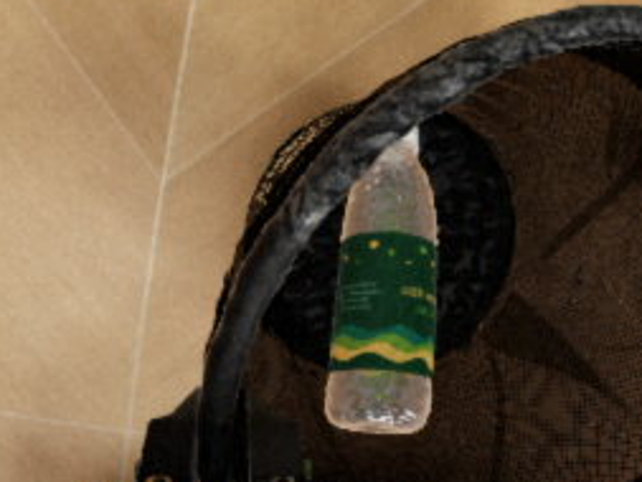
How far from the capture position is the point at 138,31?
1.275 ft

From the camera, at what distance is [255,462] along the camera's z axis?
13.9 cm

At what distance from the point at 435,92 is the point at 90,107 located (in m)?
0.323

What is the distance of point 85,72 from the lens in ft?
1.267

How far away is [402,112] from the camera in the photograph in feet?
0.432

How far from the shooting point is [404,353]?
0.303m

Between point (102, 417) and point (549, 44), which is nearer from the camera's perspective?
point (549, 44)

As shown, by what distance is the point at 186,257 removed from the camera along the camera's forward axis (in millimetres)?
435

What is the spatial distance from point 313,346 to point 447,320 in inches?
3.75

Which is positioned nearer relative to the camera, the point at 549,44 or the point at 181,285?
the point at 549,44

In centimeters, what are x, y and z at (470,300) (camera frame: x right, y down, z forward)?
(10.2, 4.1, 41.7)

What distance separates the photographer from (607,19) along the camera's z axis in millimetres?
135

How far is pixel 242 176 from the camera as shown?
43.1 cm

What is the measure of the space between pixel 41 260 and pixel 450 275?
0.285m

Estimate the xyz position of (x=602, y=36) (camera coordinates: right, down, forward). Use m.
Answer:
(0.070, -0.048, 0.137)

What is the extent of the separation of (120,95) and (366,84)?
6.82 inches

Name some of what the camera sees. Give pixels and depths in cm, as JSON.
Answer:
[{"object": "clear plastic bottle", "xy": [386, 356], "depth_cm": 30.0}]
